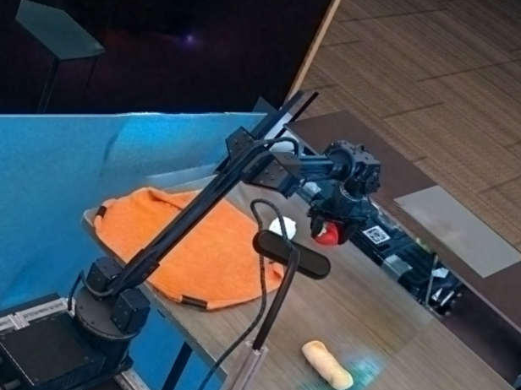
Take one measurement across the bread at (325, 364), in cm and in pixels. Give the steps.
Real span ≈ 8.6 cm
Endpoints: (307, 343), (347, 388)
Span in pixels = √((347 - 307)² + (388 - 343)²) = 60 px
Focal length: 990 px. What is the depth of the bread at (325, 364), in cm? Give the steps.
Distance = focal length × real span / span in pixels = 990 × 8.6 / 60 = 141.9 cm
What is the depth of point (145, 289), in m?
1.487
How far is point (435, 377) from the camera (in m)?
1.547
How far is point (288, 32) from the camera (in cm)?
294.4
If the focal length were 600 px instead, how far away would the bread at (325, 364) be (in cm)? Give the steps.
Distance = focal length × real span / span in pixels = 600 × 8.6 / 60 = 86.0 cm
